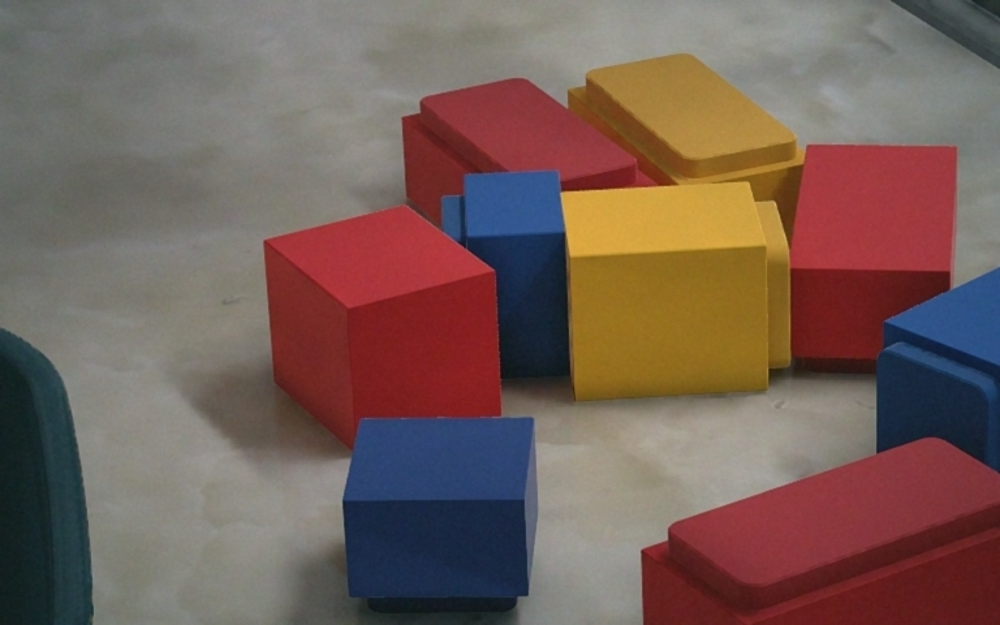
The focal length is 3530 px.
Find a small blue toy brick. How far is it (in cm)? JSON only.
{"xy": [456, 494], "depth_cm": 61.2}
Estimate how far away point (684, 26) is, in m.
0.884
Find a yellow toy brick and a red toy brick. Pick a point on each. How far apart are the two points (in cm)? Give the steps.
Yellow toy brick: at (673, 270), depth ≈ 68.4 cm
Red toy brick: at (339, 319), depth ≈ 67.0 cm
Gap in the image plane ≈ 6.5 cm
Depth gap = 68.4 - 67.0 = 1.4 cm
Total distance = √(gap in the image plane² + depth gap²) = √(6.5² + 1.4²) = 6.6 cm
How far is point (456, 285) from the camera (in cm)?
67.6
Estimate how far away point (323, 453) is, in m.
0.681
